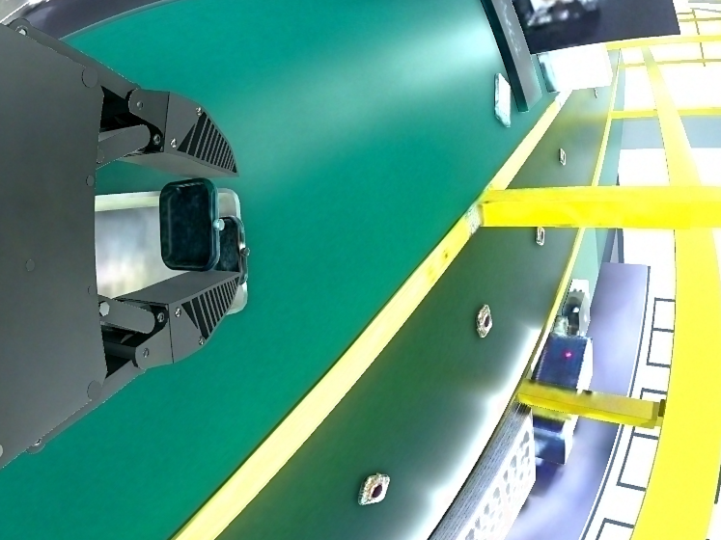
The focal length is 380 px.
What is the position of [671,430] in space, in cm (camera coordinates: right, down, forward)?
(51.2, 26.3, 43.4)

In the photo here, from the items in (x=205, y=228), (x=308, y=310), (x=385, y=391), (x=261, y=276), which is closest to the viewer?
(x=205, y=228)

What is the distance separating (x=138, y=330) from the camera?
0.10 meters

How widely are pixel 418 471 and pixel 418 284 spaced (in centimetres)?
26.9

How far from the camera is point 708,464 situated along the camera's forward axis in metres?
0.35

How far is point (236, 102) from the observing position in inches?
10.23

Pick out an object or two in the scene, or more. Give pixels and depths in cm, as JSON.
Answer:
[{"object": "small white packet", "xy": [501, 85], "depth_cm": 57.0}]

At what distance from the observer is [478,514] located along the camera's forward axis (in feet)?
1.76

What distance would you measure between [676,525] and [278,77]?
73.7 cm

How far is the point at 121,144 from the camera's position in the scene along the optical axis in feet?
0.29

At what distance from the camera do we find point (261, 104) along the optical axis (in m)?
0.28

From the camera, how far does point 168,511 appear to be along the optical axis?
0.23 meters

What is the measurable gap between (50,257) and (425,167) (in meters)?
0.42

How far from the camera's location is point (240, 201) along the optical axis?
271mm

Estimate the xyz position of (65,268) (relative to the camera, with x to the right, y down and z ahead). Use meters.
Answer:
(-0.061, 0.000, 0.062)

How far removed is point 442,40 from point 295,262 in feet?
1.27

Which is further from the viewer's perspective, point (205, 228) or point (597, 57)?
point (597, 57)

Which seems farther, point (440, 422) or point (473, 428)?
point (473, 428)
